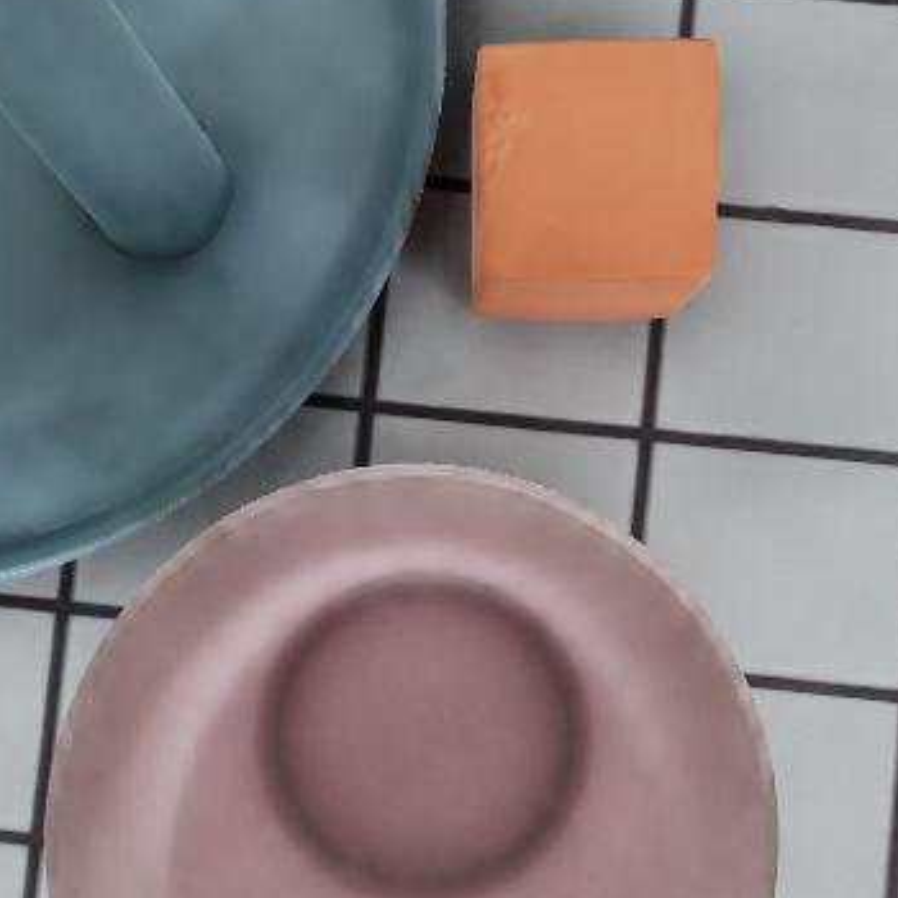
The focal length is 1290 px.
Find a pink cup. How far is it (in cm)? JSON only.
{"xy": [516, 722], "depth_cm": 21.1}
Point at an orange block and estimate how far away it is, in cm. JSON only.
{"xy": [640, 129], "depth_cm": 18.4}
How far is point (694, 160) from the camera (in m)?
0.184
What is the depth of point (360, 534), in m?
0.170
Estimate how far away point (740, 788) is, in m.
0.138
